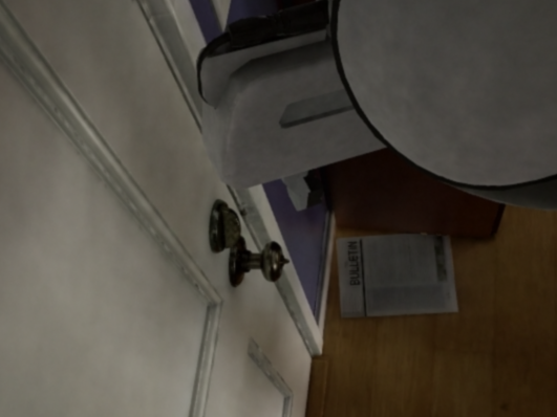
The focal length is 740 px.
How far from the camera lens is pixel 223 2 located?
0.805 meters

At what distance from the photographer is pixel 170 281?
2.485 feet

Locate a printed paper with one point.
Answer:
[385,275]

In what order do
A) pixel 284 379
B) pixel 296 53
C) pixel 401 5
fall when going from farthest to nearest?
1. pixel 284 379
2. pixel 296 53
3. pixel 401 5

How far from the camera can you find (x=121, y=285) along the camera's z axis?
2.059 ft

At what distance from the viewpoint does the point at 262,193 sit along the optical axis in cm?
100.7

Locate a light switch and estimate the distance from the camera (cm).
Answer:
(221, 12), 79.9 cm

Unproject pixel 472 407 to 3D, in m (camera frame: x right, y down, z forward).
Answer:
(0.445, 0.456, 1.705)

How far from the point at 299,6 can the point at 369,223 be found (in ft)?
5.185

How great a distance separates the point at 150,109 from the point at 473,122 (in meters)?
0.487

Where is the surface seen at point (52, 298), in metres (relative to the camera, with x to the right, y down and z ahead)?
(-0.157, 0.062, 0.508)

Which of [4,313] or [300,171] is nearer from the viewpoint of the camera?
[300,171]

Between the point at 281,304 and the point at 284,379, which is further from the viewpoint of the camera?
the point at 284,379

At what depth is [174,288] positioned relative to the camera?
77.3 centimetres

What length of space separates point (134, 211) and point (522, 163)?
50.0cm

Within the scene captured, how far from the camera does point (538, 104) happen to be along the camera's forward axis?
15.3 cm

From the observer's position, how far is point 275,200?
1208mm

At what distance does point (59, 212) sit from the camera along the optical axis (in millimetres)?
509

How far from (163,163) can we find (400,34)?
1.691 feet
